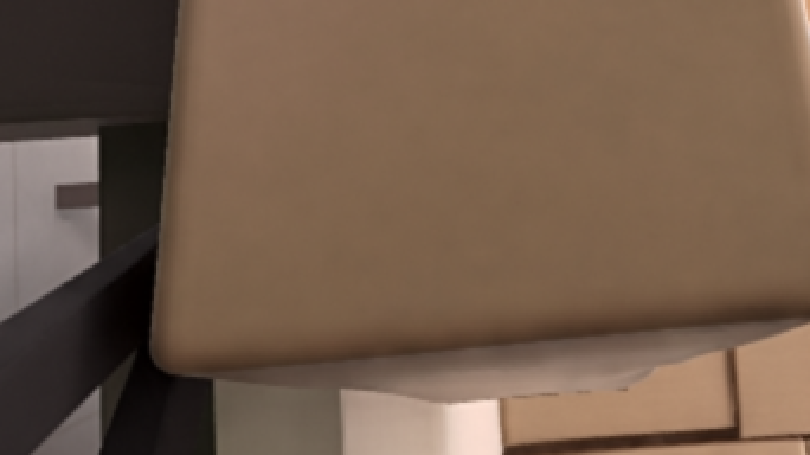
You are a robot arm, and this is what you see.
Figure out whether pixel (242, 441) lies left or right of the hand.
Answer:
left
